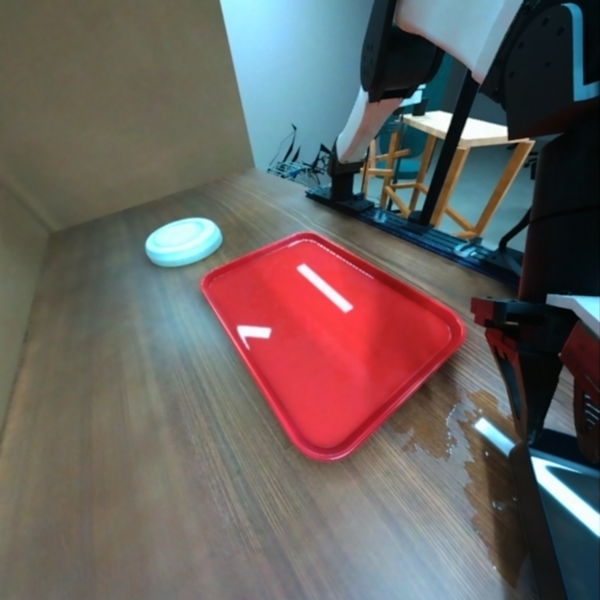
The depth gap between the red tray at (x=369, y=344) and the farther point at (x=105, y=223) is 0.403 m.
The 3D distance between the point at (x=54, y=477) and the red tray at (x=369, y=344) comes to 0.408 m.
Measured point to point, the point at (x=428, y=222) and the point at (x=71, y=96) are 1.023 m apart.
